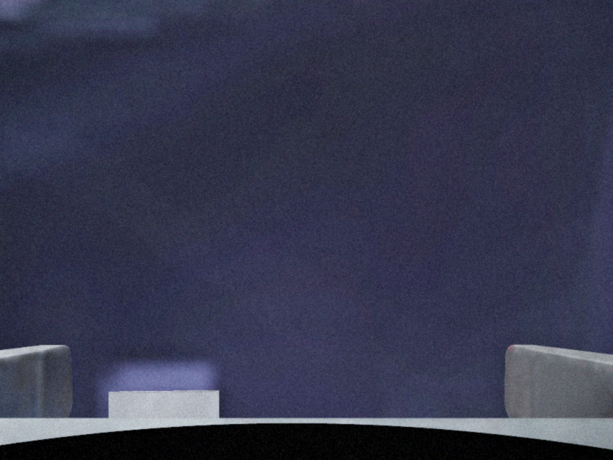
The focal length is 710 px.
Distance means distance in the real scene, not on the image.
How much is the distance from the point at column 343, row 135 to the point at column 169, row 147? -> 4 centimeters
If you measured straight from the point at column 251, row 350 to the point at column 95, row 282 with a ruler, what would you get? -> 4 centimeters
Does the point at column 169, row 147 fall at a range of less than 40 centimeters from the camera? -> Yes
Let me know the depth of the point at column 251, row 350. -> 16 centimeters
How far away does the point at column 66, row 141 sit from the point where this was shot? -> 15 centimeters
